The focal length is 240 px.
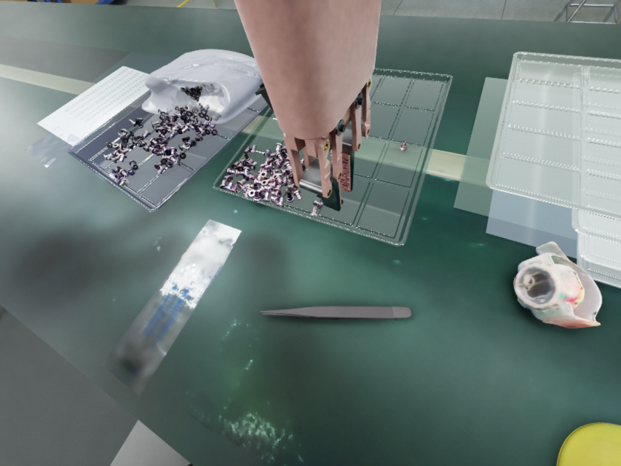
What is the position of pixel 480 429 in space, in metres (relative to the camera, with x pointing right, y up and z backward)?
(0.124, -0.144, -0.180)

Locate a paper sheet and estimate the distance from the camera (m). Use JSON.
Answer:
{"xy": [122, 82], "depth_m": 0.495}

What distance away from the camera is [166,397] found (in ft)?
0.693

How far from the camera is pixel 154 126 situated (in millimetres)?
393

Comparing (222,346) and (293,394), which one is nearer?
(293,394)

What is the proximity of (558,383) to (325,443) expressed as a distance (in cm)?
18.3

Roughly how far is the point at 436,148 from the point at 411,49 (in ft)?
0.795

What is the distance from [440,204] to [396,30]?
405 millimetres

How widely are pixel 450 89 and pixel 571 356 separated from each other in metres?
0.354

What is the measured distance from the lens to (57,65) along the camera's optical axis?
1.917 ft

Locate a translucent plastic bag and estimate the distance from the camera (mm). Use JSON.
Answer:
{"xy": [220, 96], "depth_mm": 357}

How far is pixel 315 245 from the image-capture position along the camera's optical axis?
26.7 cm

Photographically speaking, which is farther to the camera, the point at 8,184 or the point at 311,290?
the point at 8,184

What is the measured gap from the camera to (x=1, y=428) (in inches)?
35.05

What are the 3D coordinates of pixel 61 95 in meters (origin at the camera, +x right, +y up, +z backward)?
(-0.535, 0.296, -0.507)

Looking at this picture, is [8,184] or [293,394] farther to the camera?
[8,184]

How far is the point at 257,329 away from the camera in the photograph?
23.1 centimetres

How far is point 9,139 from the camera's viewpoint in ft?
1.467

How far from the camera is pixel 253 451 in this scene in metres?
0.187
